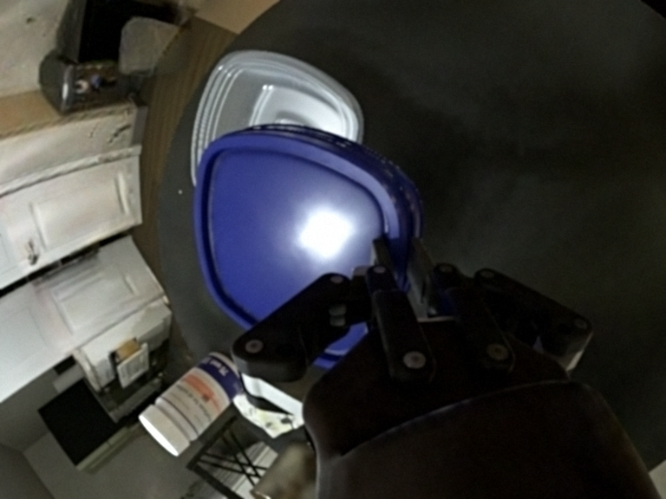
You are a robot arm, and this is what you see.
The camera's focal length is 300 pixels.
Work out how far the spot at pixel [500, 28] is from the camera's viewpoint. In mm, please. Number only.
178
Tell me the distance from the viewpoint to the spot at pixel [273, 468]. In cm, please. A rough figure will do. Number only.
51
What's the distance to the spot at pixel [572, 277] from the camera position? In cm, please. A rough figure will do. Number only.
23
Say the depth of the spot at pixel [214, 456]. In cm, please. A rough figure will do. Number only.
100
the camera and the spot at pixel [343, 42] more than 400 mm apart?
Nope.
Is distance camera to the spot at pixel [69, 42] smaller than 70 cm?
Nope.
